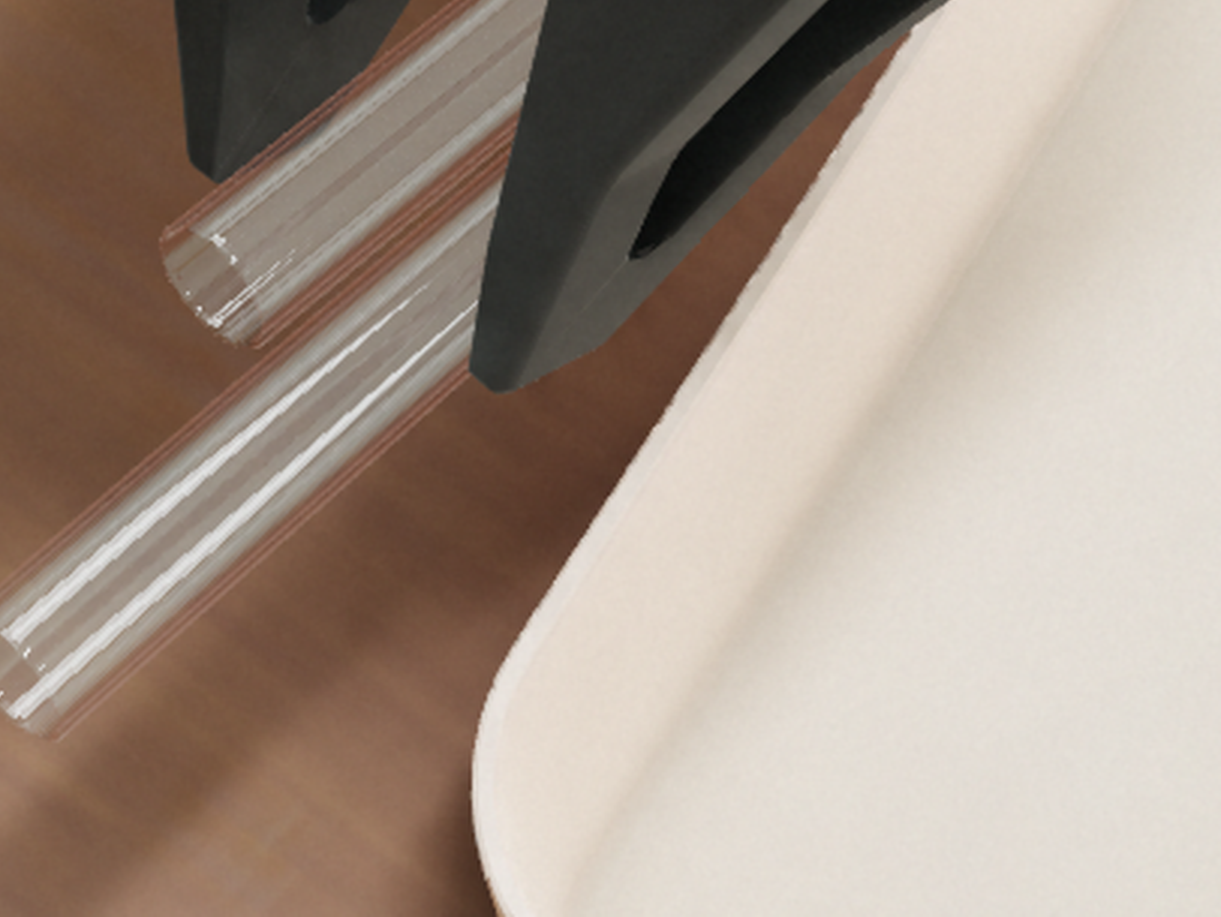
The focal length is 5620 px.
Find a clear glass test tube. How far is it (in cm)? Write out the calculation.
Pixel: (413, 148)
Edge pixels: (355, 78), (446, 192)
Size in the image = sqrt((446 - 355)^2 + (192 - 78)^2) = 146 px
True size: about 1.2 cm
Distance from the camera = focal length * true size / size in the image = 5620 * 1.2 / 146 = 46.2 cm
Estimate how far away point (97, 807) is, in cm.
50.6
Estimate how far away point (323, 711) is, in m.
0.510
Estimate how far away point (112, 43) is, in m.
0.551
